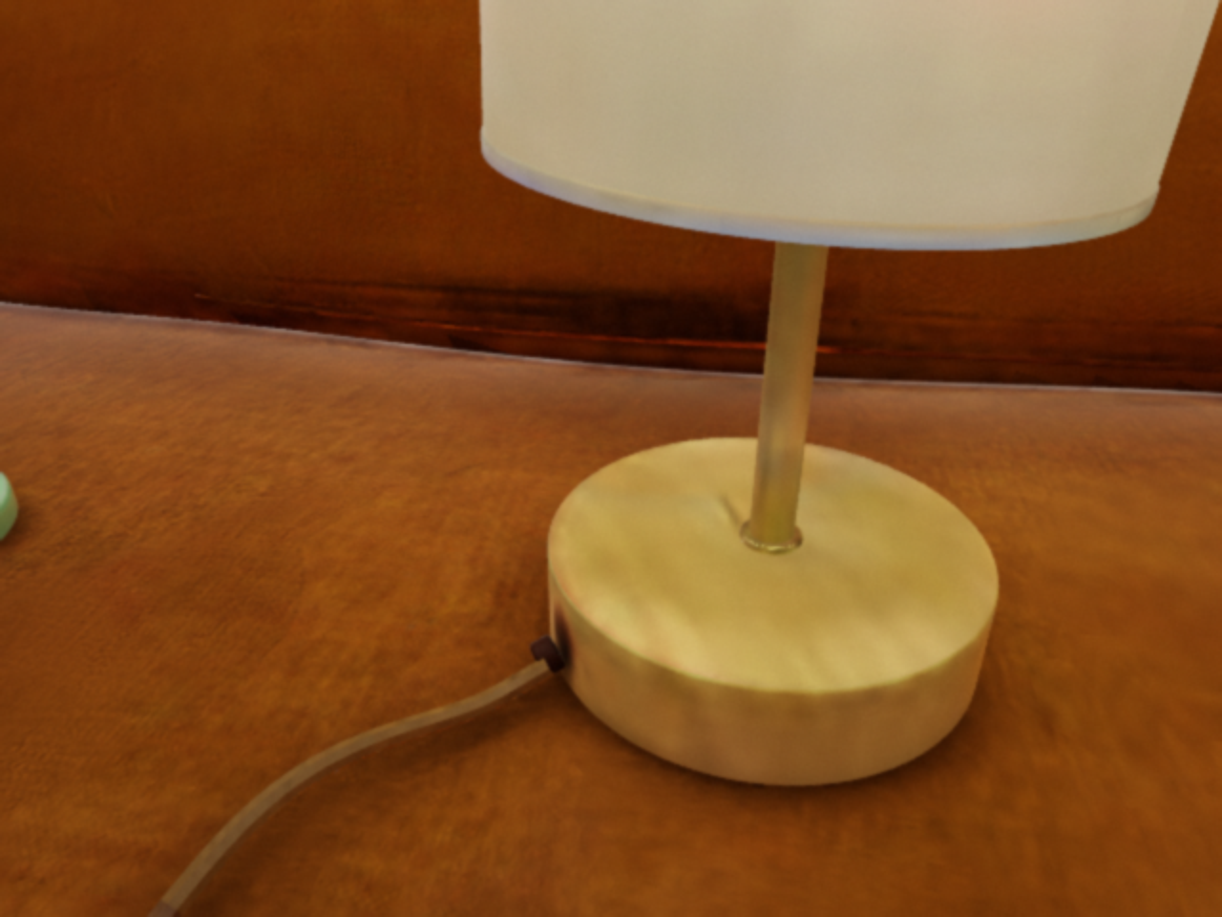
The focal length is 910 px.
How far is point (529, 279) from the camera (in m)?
0.452
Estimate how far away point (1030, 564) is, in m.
0.292
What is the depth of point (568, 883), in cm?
19.4
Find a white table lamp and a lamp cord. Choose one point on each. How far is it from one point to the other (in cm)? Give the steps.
White table lamp: at (659, 570), depth: about 23.8 cm
Lamp cord: at (367, 740), depth: about 20.8 cm
Difference in the image plane: about 7.7 cm
Depth difference = 23.8 - 20.8 = 3.0 cm
Distance = sqrt(difference in the image plane^2 + depth difference^2) = sqrt(7.7^2 + 3.0^2) = 8.3 cm
